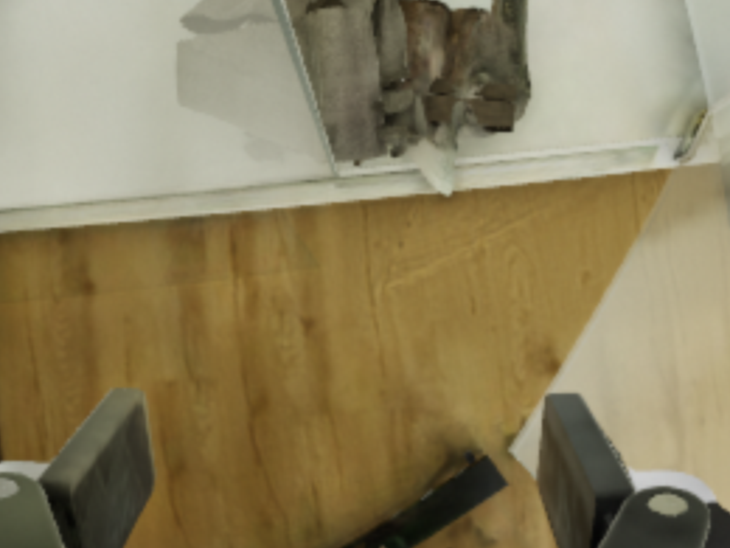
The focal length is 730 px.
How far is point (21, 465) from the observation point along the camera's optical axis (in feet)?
0.34

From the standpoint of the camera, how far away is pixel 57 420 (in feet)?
4.48

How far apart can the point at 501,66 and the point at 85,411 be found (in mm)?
1049

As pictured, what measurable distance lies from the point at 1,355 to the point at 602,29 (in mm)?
1406

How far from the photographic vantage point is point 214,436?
135.9 centimetres

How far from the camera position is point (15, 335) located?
1377 mm

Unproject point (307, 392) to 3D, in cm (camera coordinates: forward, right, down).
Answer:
(135.9, -10.8, 22.3)

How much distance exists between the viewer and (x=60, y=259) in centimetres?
138.2

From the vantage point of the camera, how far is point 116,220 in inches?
54.18

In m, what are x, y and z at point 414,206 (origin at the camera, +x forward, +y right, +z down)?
(1.371, 0.093, -0.127)

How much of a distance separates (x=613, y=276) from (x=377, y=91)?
0.58m

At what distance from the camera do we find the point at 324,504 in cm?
134.8

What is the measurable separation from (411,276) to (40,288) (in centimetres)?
74.3

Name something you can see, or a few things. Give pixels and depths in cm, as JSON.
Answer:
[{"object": "brown towel", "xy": [478, 57], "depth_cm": 127.0}]

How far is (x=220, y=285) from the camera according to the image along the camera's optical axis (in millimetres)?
1372
